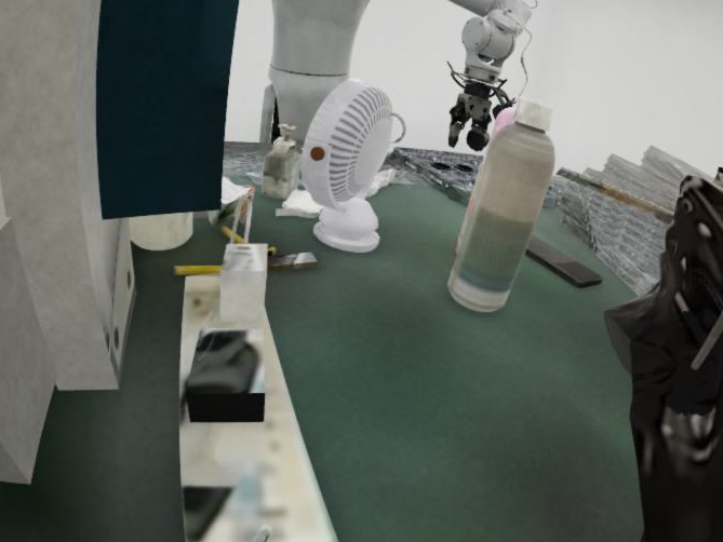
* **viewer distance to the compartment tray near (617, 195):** 0.564 m
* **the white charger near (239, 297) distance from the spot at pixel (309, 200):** 0.338 m
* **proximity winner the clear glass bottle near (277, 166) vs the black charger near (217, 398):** the black charger
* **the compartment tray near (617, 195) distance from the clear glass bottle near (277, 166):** 0.540 m
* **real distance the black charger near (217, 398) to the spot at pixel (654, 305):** 0.375 m
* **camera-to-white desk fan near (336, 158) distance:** 0.421 m
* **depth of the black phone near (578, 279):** 0.547 m
